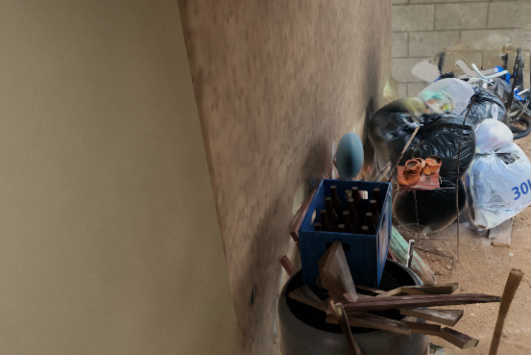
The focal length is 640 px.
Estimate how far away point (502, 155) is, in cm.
401.0
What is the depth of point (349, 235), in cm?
223.7
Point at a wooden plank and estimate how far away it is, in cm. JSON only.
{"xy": [448, 319], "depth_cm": 205.9}
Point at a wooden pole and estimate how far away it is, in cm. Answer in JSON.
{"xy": [506, 301], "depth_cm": 184.9}
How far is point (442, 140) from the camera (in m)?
3.968
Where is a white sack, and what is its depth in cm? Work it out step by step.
Pixel: (509, 179)
Endpoints: (480, 151), (513, 216)
Apparent span = √((513 - 480)² + (216 - 151)²) = 73 px
Physical span ≈ 46.2 cm
Depth = focal length × physical span / apparent span = 640 × 46.2 / 73 = 405.0 cm
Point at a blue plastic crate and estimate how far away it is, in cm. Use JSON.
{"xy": [358, 237], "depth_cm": 223.4}
